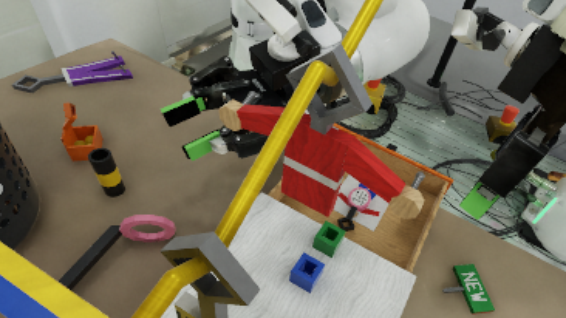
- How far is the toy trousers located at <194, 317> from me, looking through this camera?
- Estimated at 19 cm.
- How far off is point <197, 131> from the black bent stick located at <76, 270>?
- Straight line: 29 cm.
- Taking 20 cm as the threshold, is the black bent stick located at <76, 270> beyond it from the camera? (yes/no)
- Yes.
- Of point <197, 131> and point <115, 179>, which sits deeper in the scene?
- I think point <197, 131>.
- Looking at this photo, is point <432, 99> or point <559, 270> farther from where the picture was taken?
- That would be point <432, 99>.
